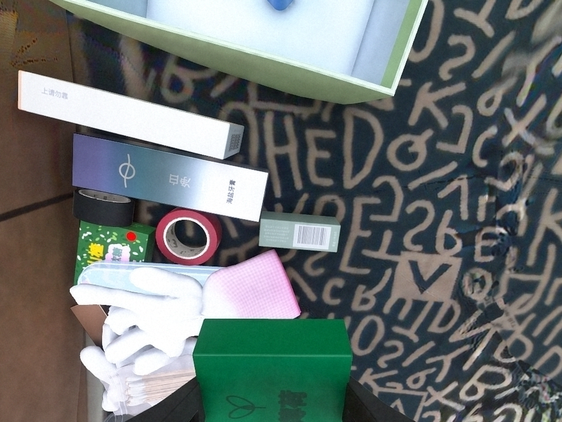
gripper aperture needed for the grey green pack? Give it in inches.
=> 1.1 inches
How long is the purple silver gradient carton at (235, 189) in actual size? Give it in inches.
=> 5.4 inches
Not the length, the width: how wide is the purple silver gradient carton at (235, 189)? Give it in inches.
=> 1.6 inches
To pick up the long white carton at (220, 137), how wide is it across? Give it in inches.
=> 0.8 inches
